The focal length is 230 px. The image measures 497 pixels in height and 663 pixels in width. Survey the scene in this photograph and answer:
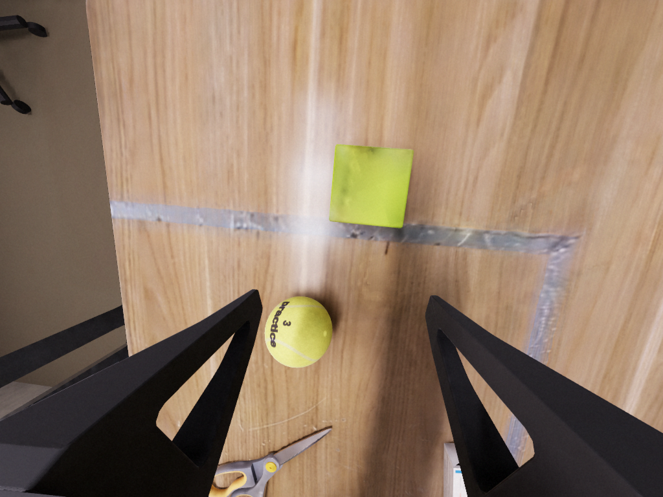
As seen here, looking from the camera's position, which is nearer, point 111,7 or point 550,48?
point 550,48

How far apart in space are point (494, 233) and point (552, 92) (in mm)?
124

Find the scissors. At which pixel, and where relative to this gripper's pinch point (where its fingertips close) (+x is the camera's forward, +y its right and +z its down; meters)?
[256, 476], offset (0.182, -0.103, 0.270)

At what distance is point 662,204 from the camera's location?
198mm

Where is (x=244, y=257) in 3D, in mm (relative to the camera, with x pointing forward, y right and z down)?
(245, -95, 10)

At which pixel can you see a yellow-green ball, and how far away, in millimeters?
(307, 321), 194 millimeters

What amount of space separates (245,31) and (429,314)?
27.8 centimetres

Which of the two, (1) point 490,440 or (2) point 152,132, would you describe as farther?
(2) point 152,132

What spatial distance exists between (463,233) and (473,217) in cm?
1.8

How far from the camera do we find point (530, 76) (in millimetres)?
190

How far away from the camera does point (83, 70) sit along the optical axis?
108.2 centimetres

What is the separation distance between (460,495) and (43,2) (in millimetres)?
2181

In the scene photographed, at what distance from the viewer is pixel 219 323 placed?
78mm

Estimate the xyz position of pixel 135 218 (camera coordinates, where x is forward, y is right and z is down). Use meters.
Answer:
(0.249, -0.216, -0.033)

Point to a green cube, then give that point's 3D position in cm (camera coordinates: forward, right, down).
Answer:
(366, 181), at (16.7, 2.6, -5.0)

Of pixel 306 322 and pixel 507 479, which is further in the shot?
pixel 306 322

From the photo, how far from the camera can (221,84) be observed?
0.215 m

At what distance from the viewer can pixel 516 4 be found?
182 mm

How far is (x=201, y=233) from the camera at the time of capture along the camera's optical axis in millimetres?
245

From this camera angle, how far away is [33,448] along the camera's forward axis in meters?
0.038
